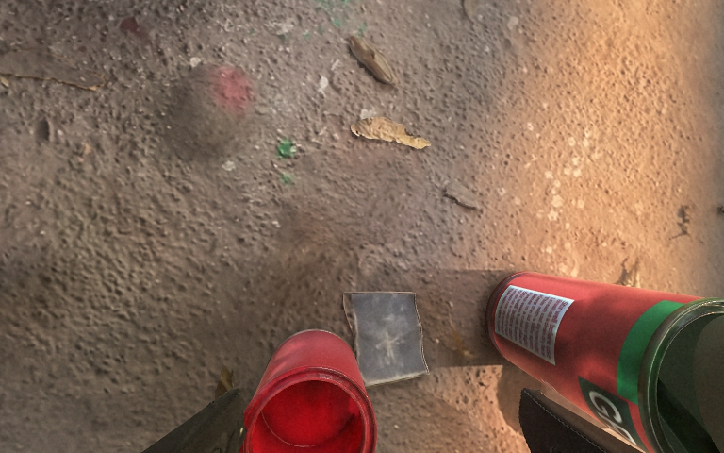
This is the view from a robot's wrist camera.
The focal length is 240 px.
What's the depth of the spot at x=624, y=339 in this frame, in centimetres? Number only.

12.2

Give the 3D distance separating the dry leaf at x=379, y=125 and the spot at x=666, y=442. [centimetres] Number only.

25.6

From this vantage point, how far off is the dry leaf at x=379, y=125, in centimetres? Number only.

22.2

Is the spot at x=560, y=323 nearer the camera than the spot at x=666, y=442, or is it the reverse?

spot at x=666, y=442

